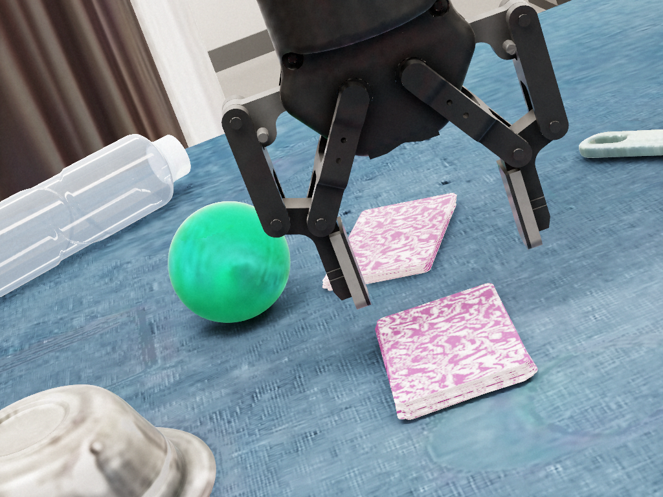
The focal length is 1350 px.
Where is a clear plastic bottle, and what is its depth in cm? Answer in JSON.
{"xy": [119, 193], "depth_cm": 90.5}
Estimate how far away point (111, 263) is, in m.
0.876
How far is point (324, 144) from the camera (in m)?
0.585
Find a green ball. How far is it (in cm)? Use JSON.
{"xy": [228, 285], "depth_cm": 67.9}
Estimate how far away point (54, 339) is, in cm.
78.5
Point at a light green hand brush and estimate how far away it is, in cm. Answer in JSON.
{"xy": [614, 148], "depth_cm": 74.2}
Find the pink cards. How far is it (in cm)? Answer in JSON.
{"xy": [480, 338], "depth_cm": 58.4}
